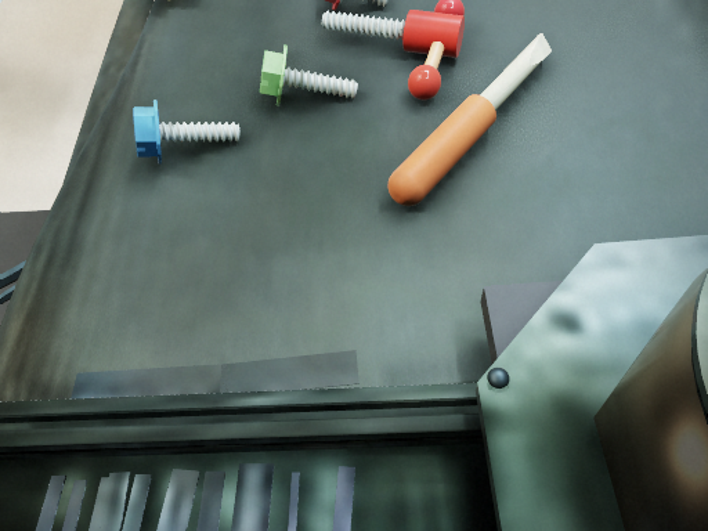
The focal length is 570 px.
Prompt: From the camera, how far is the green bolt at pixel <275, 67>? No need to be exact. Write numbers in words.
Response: thirty-three centimetres

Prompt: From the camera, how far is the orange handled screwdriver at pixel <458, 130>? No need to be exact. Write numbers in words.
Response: thirty centimetres

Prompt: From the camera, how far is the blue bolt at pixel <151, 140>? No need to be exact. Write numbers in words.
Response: thirty-one centimetres

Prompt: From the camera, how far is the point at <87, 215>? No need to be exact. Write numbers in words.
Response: thirty-two centimetres

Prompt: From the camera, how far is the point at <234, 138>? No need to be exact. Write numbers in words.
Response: thirty-four centimetres

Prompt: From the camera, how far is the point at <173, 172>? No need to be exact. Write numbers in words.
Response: thirty-three centimetres

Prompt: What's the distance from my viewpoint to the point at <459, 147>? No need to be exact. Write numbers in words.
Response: thirty centimetres

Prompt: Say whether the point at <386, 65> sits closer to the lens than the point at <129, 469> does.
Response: no

